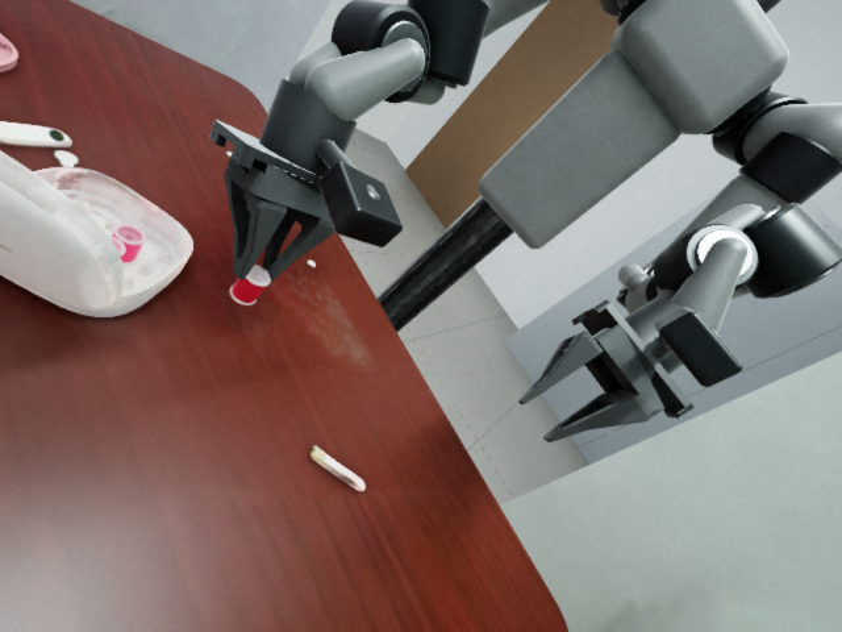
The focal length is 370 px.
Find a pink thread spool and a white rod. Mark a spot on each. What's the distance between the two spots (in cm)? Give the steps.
Pink thread spool: at (136, 235), depth ≈ 31.9 cm
White rod: at (326, 464), depth ≈ 33.7 cm
Gap in the image plane ≈ 25.8 cm
Depth gap = 33.7 − 31.9 = 1.8 cm
Straight-line distance = √(gap in the image plane² + depth gap²) = √(25.8² + 1.8²) = 25.9 cm
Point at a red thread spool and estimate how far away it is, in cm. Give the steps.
Position in the image: (249, 290)
Opposite edges: (236, 302), (264, 269)
Apparent span = √((264 − 236)² + (302 − 269)²) = 43 px
True span ≈ 3.5 cm
Depth = focal length × true span ÷ apparent span = 370 × 3.5 ÷ 43 = 30.1 cm
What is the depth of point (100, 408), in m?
0.253
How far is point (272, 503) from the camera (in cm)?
29.3
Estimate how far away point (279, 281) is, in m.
0.444
